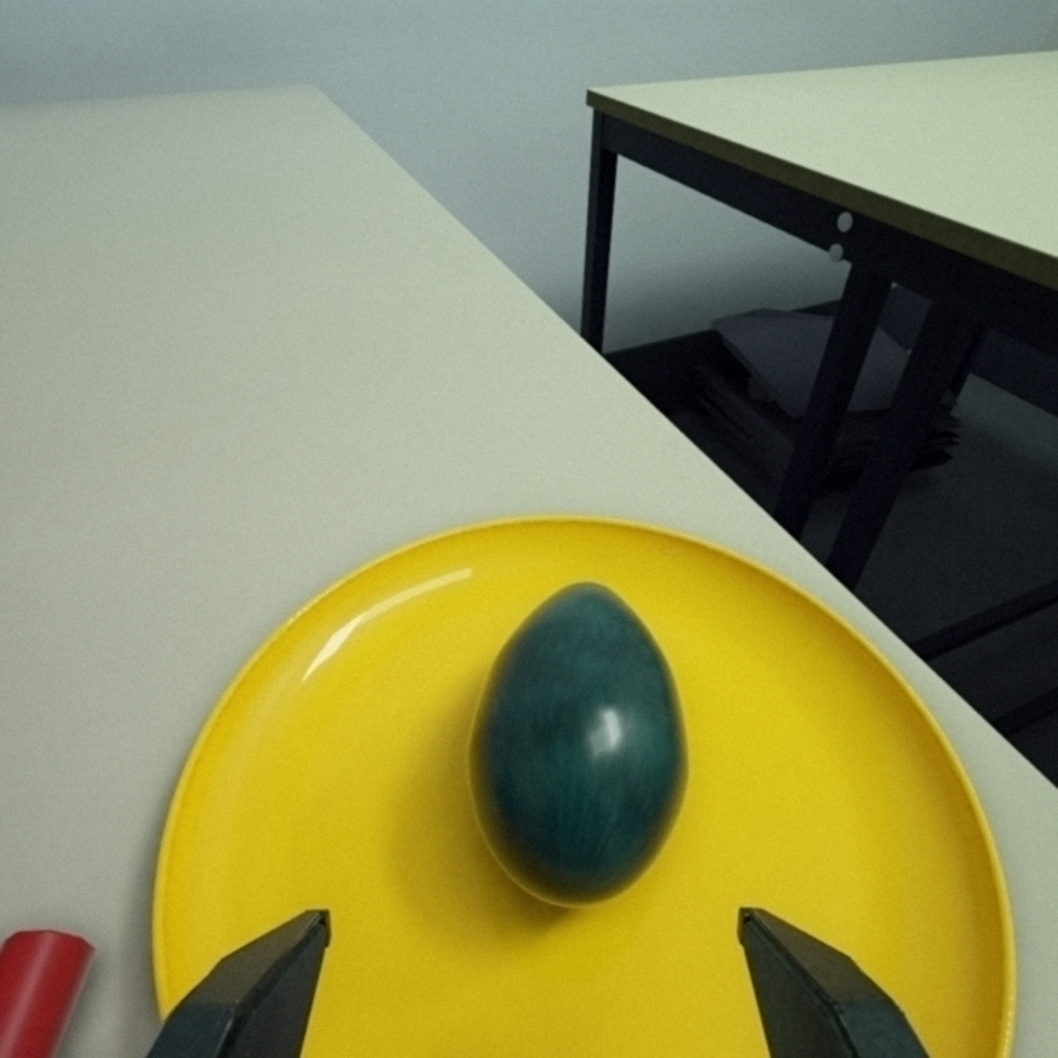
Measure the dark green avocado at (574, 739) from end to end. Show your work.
Actual size ≈ 7.2 cm
Edges: (548, 597), (604, 902)
Apparent size = sqrt((604 - 548)^2 + (902 - 597)^2) = 310 px
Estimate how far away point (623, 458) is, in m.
0.319
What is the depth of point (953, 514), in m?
1.524
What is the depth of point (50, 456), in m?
0.318
